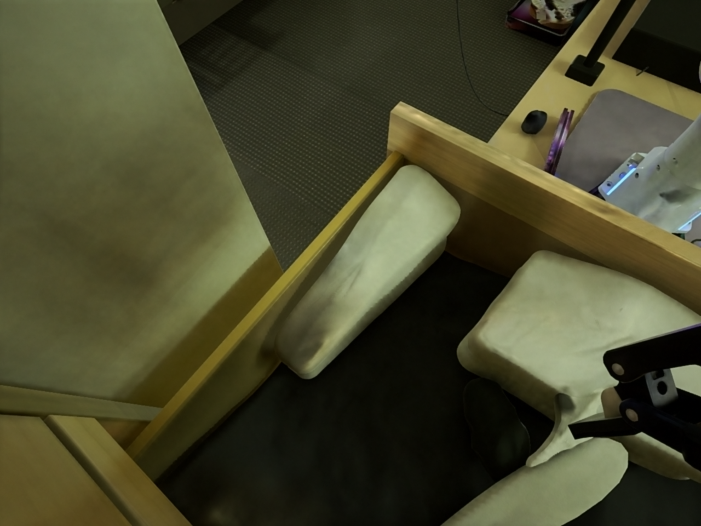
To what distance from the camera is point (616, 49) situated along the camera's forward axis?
107.5cm

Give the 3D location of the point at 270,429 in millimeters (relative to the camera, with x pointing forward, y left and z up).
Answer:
(353, 77, -160)

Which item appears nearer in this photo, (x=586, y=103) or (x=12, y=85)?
(x=12, y=85)

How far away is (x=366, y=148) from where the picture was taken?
193.9cm

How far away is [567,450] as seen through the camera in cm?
26.2

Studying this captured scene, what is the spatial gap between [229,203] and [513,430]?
27.5cm

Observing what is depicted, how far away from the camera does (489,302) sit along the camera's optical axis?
0.407m

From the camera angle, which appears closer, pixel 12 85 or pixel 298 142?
pixel 12 85

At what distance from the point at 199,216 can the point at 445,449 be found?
28.1cm

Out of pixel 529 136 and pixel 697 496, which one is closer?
pixel 697 496

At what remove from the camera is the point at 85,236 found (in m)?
0.193

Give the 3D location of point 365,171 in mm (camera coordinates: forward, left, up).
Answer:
(1873, -77, 467)

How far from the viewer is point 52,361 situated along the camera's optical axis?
0.722 feet

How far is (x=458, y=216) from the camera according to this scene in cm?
36.2

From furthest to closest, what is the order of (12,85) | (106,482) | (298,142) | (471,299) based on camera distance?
(298,142)
(471,299)
(106,482)
(12,85)

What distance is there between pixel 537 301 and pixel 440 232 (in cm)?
10.5

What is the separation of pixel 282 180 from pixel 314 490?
66.72 inches

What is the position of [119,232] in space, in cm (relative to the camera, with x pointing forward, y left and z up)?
(20.9, 13.2, 1.7)

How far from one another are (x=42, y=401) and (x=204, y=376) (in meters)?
0.100

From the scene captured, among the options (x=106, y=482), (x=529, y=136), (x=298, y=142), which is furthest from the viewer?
(x=298, y=142)

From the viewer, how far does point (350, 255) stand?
0.323m

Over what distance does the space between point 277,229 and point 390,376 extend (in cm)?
143.8

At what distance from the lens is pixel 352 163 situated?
1.898 metres
